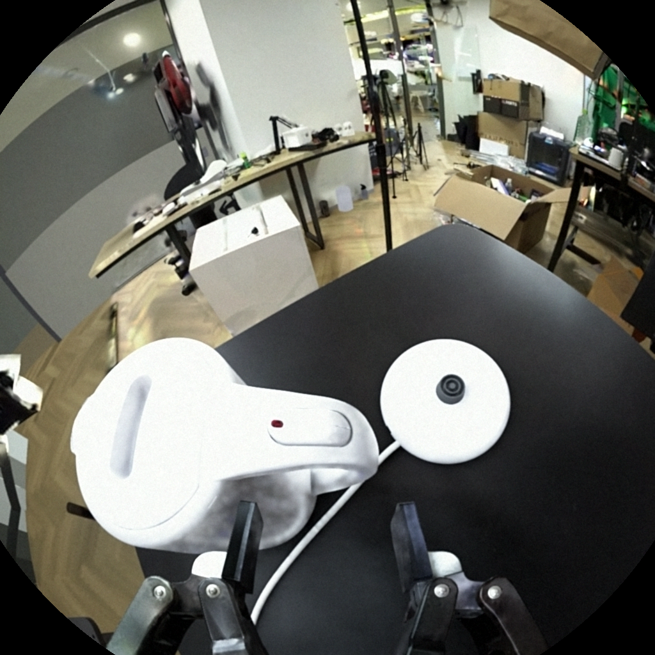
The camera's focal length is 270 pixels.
Determine whether the white power cord near <298, 550> is located at a distance greater than 30 cm from the camera. (yes/no) Answer: No
Tell me the distance from the camera to the surface at <466, 448>. (in cm) Just the number. Answer: 19.7
For this image, is the camera closer to the white kettle near <262, 445> or not, when compared with the surface at <586, 381>? (yes/no) Answer: Yes
